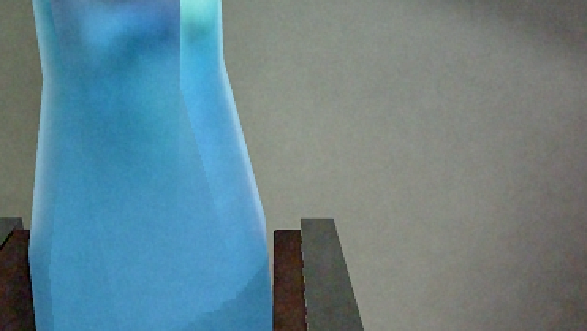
Q1. How far off is the spot at 253,201 from whoever took this picture?
A1. 69 mm

Q2. Give the depth of the spot at 344,277 relative to the camera.
A2. 65 mm

Q3. Could you work out the distance between the spot at 344,277 and the spot at 83,290?
A3. 26 mm

Q4. need distance the spot at 225,151 to the spot at 84,192
A4. 14 mm

Q5. Please give distance of the spot at 253,201 from the spot at 195,140.
A5. 11 mm

Q6. How far does the camera sit from the spot at 83,290?
A6. 66 mm

